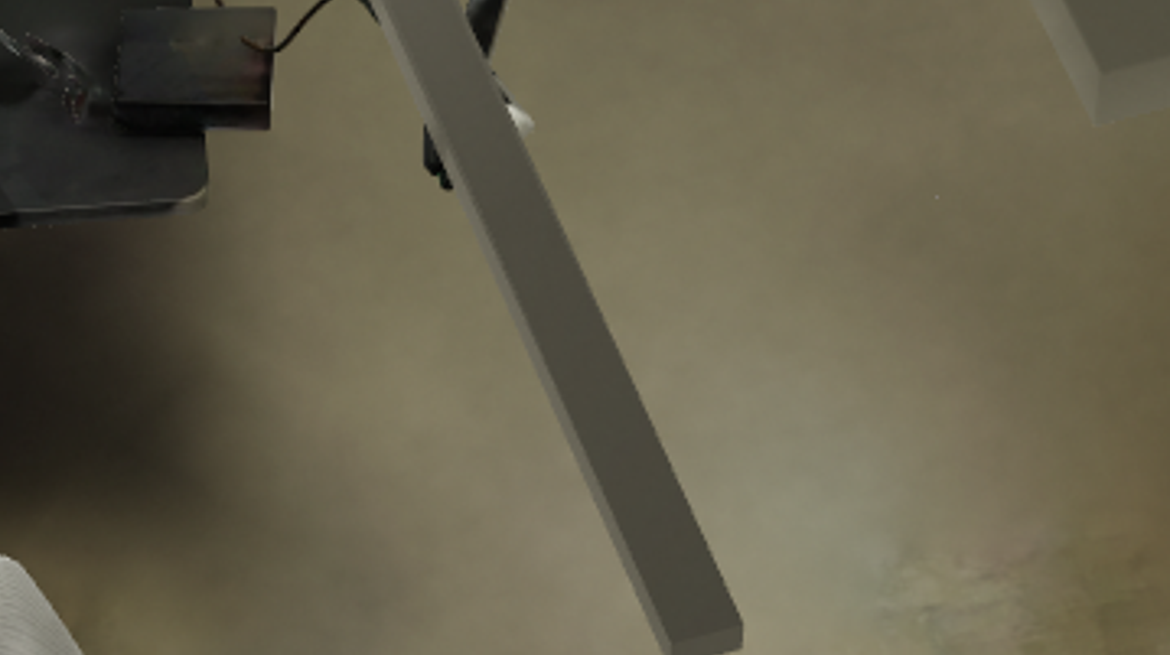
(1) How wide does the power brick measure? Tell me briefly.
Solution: Approximately 0.10 m.
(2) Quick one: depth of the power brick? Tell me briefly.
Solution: It's 4.91 m away.
